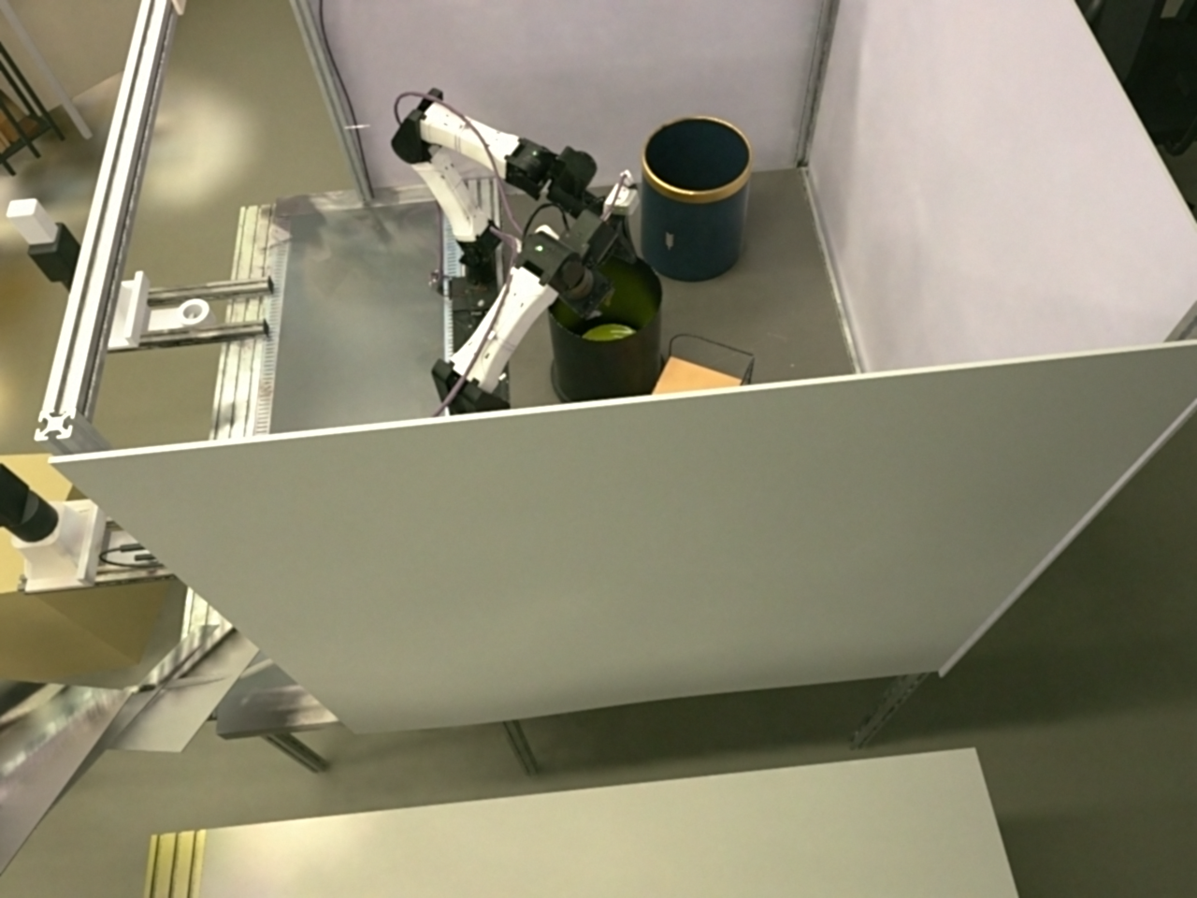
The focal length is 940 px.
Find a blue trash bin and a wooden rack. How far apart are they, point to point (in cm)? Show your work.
Blue trash bin: pixel (697, 189), depth: about 213.2 cm
Wooden rack: pixel (689, 381), depth: about 172.8 cm
Gap in the image plane: about 46.6 cm
Depth gap = 213.2 - 172.8 = 40.4 cm
Total distance = sqrt(gap in the image plane^2 + depth gap^2) = sqrt(46.6^2 + 40.4^2) = 61.7 cm
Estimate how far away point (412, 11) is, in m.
1.864
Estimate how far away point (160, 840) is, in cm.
153.6
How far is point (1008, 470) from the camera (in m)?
1.005
